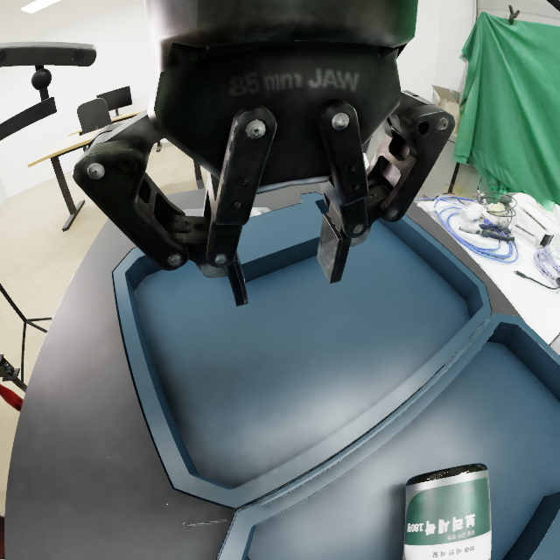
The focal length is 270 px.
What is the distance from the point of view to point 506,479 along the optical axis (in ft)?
0.457

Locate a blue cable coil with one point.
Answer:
(482, 249)

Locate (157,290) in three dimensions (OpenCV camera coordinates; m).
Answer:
(-0.137, 0.011, 0.282)

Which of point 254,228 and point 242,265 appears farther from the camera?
point 254,228

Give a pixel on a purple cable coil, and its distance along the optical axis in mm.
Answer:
(555,267), 401 mm

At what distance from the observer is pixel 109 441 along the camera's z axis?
19.4 centimetres

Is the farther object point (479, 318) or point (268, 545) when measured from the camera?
point (479, 318)

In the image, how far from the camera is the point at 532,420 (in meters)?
0.174

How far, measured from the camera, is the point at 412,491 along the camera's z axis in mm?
131

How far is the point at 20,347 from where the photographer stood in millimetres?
1046

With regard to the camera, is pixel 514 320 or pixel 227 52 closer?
pixel 227 52

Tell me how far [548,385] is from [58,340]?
0.627 m

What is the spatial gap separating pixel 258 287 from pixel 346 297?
0.096 m

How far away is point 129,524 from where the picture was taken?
13.8 cm

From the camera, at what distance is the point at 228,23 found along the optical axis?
33 millimetres

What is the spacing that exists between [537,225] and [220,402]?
793 mm

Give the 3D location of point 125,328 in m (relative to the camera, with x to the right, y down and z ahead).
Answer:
(-0.137, 0.043, 0.214)

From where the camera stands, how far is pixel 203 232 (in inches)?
4.26

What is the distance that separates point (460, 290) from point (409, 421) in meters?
0.205
